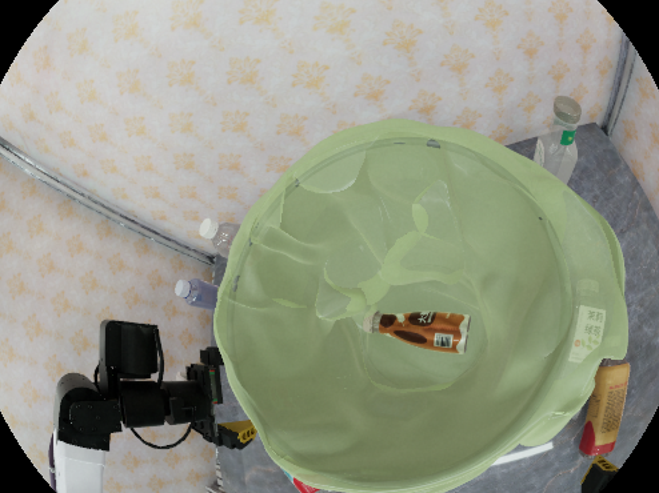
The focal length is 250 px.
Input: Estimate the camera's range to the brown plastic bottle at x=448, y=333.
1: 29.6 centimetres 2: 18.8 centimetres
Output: 1
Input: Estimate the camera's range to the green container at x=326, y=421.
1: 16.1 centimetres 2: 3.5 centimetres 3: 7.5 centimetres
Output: 1
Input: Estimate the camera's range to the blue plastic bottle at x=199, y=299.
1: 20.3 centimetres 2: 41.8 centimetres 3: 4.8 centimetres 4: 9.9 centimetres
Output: 2
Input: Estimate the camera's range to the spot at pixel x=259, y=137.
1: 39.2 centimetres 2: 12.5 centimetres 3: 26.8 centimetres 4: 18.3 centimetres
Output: 1
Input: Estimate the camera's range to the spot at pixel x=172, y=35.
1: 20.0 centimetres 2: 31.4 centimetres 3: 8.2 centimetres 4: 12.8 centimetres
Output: 1
